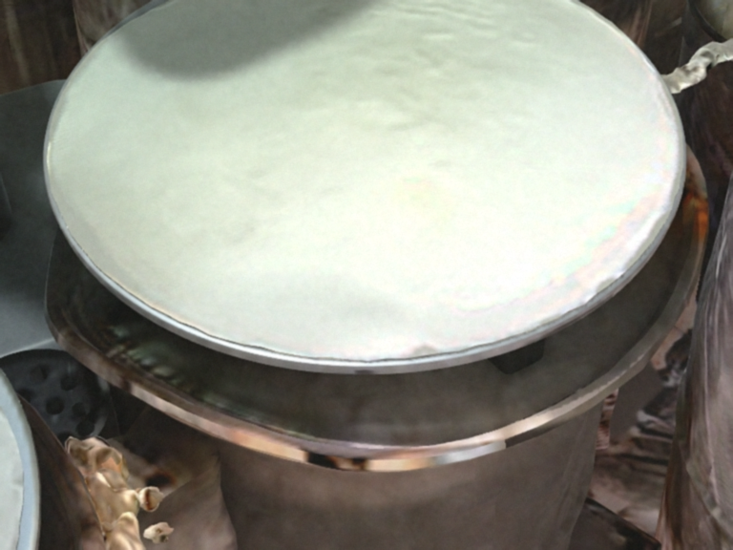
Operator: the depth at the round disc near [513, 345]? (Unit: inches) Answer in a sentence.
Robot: Relative to the camera, the round disc near [513, 345] sits at a depth of 27.5 inches.
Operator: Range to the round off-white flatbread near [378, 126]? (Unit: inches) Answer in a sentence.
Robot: The distance from the camera to the round off-white flatbread near [378, 126] is 32.2 inches.
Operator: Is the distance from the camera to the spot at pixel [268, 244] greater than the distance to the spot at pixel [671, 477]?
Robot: no
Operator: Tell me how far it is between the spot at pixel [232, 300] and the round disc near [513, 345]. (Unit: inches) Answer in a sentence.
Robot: Going straight from the spot at pixel [232, 300] to the round disc near [513, 345] covers 6.1 inches.
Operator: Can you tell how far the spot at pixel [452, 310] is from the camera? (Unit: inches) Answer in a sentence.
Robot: The distance from the camera to the spot at pixel [452, 310] is 28.0 inches.
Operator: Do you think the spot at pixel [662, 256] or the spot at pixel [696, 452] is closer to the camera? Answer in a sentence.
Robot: Of the spot at pixel [662, 256] and the spot at pixel [696, 452], the camera is closer to the spot at pixel [662, 256].
